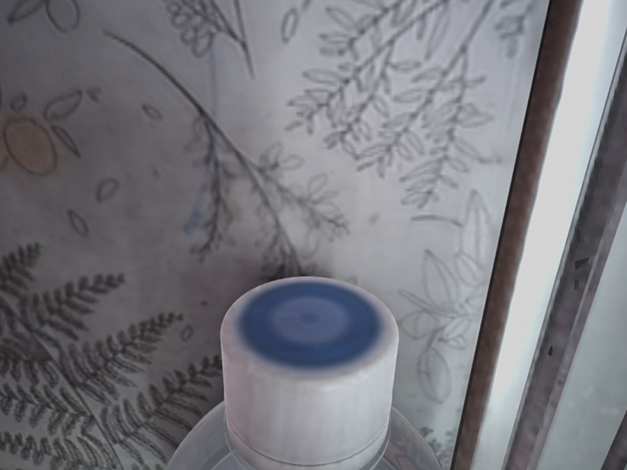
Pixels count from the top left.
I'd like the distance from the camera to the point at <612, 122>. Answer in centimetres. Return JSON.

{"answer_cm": 8.7}

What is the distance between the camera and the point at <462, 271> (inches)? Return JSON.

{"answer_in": 3.8}

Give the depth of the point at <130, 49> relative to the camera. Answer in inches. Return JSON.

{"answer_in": 3.1}

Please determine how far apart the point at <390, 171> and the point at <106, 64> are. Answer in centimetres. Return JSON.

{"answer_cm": 6.4}

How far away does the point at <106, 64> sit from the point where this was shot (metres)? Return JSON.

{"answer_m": 0.079}

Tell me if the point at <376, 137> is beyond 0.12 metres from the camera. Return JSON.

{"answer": false}

